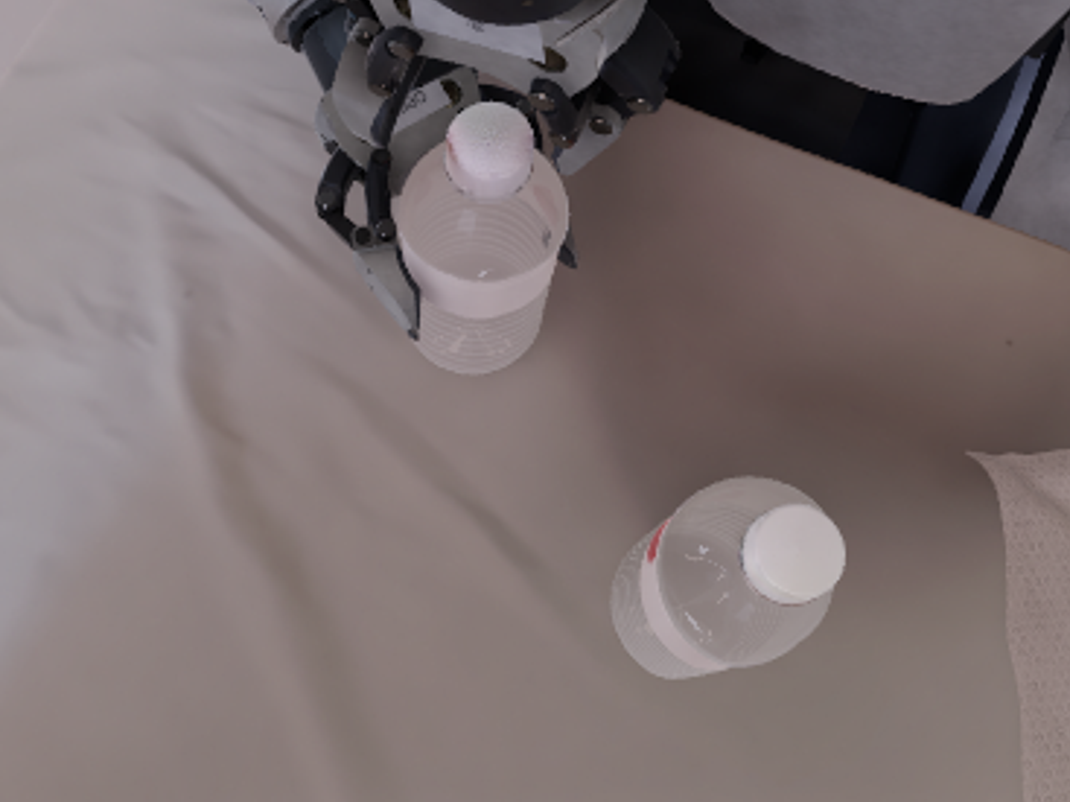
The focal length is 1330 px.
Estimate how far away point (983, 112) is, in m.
0.886
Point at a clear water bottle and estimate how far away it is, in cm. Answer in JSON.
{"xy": [698, 631], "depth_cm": 48.0}
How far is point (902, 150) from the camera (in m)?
1.096
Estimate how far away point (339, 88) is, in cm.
41.7
